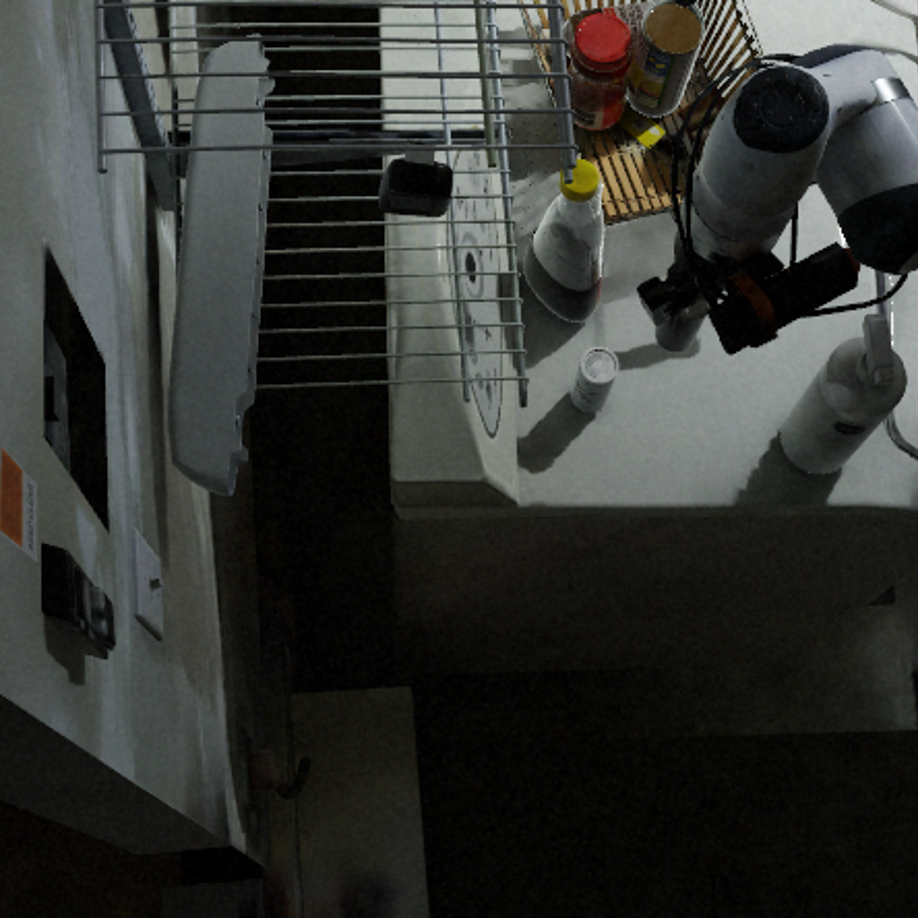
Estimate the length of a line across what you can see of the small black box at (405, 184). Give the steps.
True size ≈ 4.8 cm
Endpoints: (380, 184), (452, 184)
Size in pixels = 452 − 380 = 72 px
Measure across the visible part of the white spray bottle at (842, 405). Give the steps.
True size ≈ 8.4 cm
Endpoints: (811, 380), (874, 431)
Size in pixels = √((874 − 811)² + (431 − 380)²) = 81 px
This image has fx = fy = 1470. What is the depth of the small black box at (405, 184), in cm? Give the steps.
Depth = focal length × true size / size in pixels = 1470 × 4.8 / 72 = 98.0 cm
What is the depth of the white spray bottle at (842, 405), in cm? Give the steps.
Depth = focal length × true size / size in pixels = 1470 × 8.4 / 81 = 152.4 cm
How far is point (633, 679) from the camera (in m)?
2.51
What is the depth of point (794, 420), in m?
1.59
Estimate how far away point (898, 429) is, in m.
1.70
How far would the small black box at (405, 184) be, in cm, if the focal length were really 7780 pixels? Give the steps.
Depth = focal length × true size / size in pixels = 7780 × 4.8 / 72 = 518.7 cm
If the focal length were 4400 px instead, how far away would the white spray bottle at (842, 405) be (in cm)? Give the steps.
Depth = focal length × true size / size in pixels = 4400 × 8.4 / 81 = 456.3 cm
